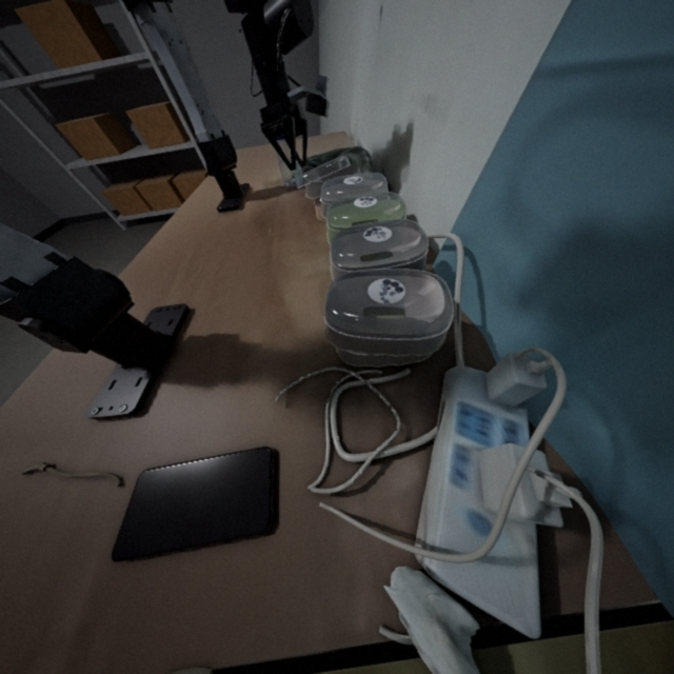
What's the camera's distance to the off-white cable near (520, 471)? Answer in a sentence. -> From the lens, the off-white cable near (520, 471) is about 9.5 cm away.
If you measured the black phone near (245, 477) with a tape, what would you get along its longest side? Answer in a sentence. -> The estimate for the length of the black phone near (245, 477) is 15.0 cm.
Which of the two, the black phone near (245, 477) or the crumpled white tissue, is further from the camera? Answer in a sentence. -> As for the black phone near (245, 477) and the crumpled white tissue, the farther away is the black phone.
